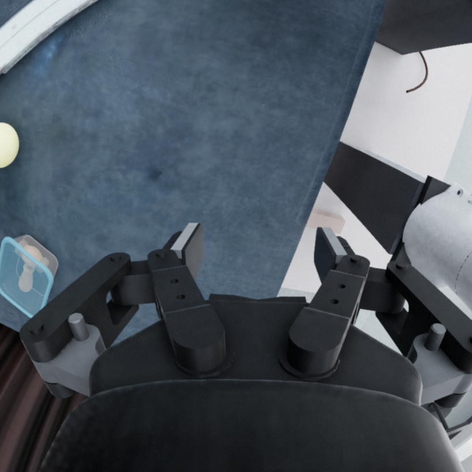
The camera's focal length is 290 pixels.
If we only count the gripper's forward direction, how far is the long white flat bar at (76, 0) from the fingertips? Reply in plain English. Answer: Ignoring sideways offset, the long white flat bar at (76, 0) is ahead of the fingertips along the tool axis by 20.6 cm.
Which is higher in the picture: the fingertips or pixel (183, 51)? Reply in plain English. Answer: In the picture, pixel (183, 51) appears higher than the fingertips.
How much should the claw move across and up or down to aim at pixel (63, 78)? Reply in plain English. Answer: Aiming the tool tip at pixel (63, 78) without moving forward requires 29.8 cm to the left and 15.5 cm up.
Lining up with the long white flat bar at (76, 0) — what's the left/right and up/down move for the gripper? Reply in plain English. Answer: Centering the claw on the long white flat bar at (76, 0) means moving it 26.2 cm to the left and 26.7 cm up.
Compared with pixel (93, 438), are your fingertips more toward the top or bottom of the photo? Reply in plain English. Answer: The fingertips are nearer the top of the photo than pixel (93, 438).
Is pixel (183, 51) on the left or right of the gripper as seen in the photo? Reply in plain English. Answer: Measured against the claw, pixel (183, 51) lies left.
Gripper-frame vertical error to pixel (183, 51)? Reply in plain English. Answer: To bring the jaws onto pixel (183, 51) vertically in the wrist view, the gripper should travel 16.5 cm up.
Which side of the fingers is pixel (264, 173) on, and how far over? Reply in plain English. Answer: Relative to the jaws, the side-to-side position of pixel (264, 173) is 0.4 cm to the right.
